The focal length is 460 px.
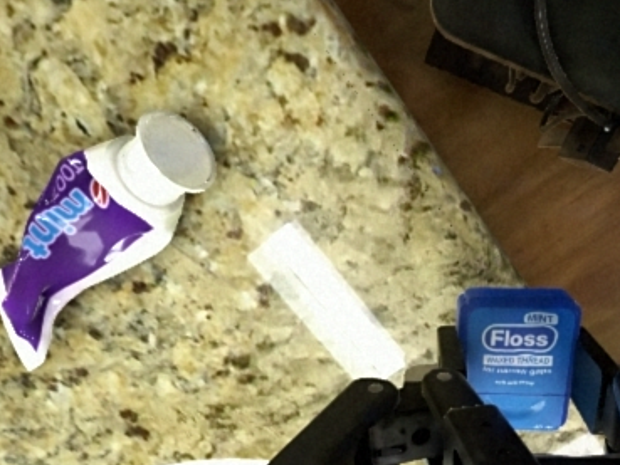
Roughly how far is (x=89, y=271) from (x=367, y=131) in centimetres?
13.4

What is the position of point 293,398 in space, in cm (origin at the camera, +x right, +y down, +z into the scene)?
(-0.6, 8.7, 23.2)

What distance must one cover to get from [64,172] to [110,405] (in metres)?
0.12

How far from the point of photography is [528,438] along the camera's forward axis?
0.21 meters

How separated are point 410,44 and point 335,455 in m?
0.98

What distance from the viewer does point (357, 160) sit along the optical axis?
0.664 feet

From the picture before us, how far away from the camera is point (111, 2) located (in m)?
0.21

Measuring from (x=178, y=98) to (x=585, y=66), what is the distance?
233 mm

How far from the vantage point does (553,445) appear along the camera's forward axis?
0.667 feet

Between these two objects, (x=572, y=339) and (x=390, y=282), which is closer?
(x=572, y=339)

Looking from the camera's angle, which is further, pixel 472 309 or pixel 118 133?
pixel 118 133

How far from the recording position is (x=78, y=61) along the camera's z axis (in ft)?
0.73

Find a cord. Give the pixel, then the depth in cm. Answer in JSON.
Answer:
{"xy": [565, 84], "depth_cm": 26.6}

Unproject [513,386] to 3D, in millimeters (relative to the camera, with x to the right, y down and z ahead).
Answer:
(69, 52, 137)

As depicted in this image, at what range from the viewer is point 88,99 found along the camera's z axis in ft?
0.74

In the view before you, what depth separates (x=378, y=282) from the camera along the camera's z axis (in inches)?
8.26

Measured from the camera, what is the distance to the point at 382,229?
20.5 cm
